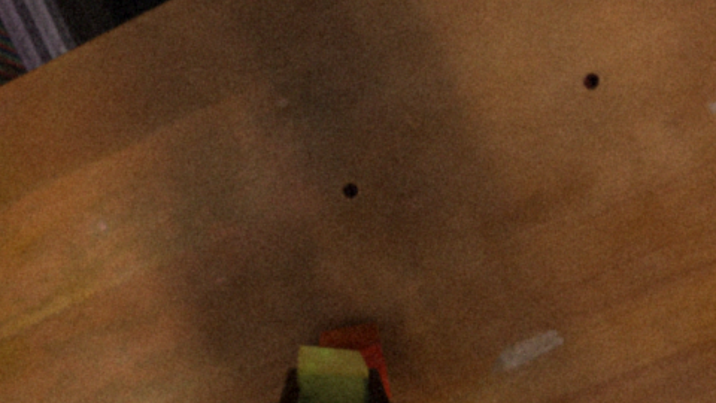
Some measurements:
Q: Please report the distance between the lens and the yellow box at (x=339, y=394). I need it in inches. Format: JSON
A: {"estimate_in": 5.0}
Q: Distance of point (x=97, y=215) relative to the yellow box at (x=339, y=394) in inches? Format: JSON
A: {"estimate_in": 7.6}
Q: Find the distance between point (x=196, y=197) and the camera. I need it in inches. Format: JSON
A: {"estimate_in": 8.3}
